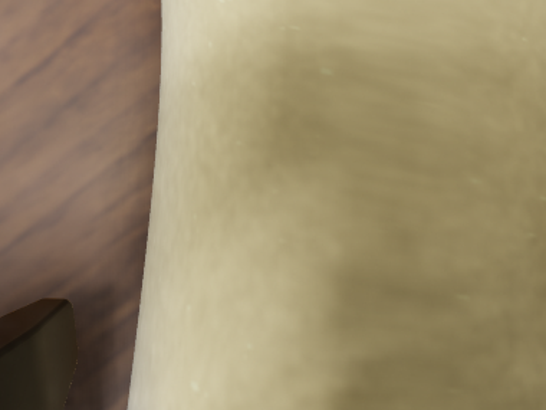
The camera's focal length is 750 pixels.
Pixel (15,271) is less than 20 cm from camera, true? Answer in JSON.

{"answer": true}

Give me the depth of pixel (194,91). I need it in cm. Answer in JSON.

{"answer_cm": 11.5}

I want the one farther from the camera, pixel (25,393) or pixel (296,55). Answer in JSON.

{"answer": "pixel (296,55)"}

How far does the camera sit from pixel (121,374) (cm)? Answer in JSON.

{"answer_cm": 12.5}

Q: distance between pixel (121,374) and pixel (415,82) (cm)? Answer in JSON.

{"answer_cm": 6.7}

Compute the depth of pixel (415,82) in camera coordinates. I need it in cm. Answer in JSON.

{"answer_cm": 11.2}

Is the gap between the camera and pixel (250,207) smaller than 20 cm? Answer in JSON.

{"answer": true}

